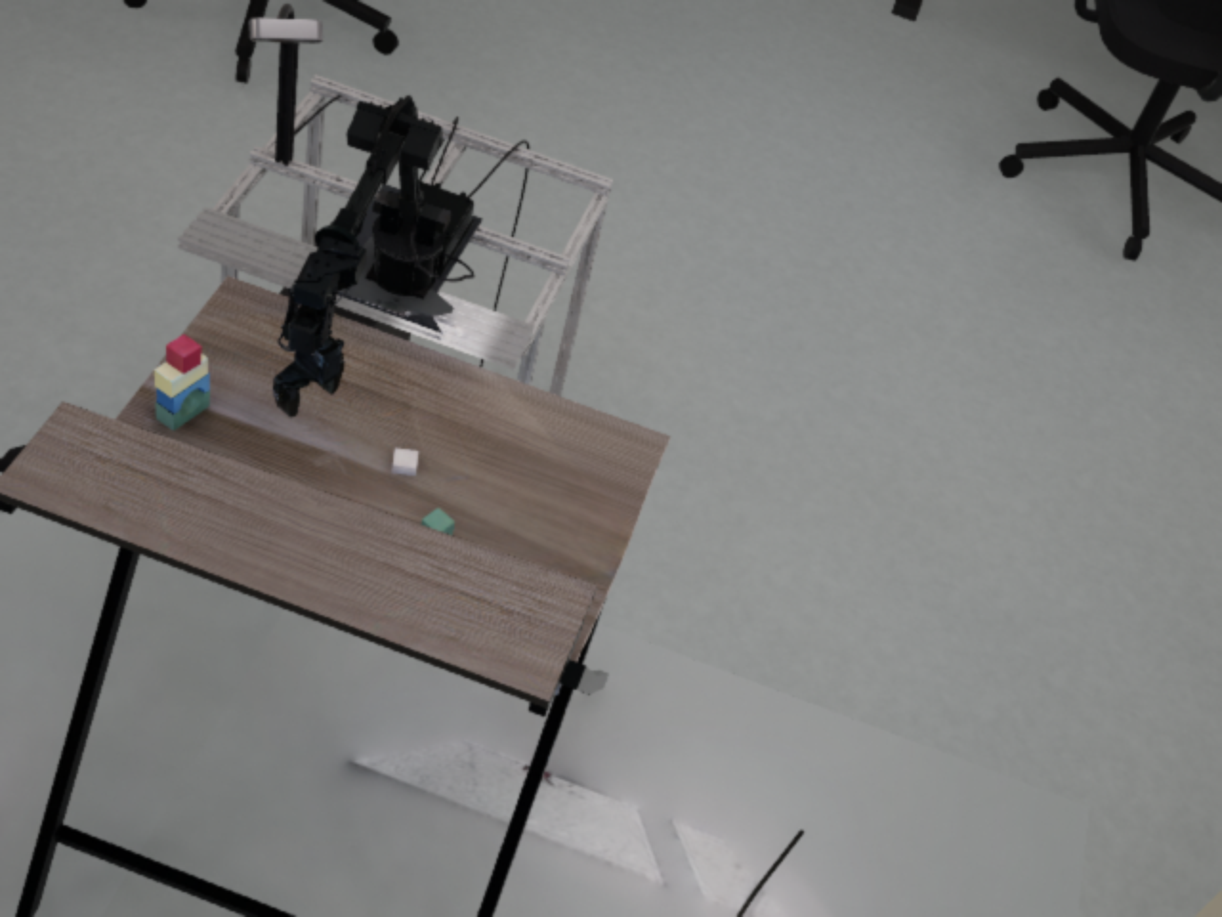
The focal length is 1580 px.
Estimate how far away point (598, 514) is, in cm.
198.6
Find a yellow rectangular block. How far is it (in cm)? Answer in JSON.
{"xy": [168, 375], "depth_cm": 188.5}
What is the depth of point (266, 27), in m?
1.938
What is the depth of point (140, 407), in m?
1.961
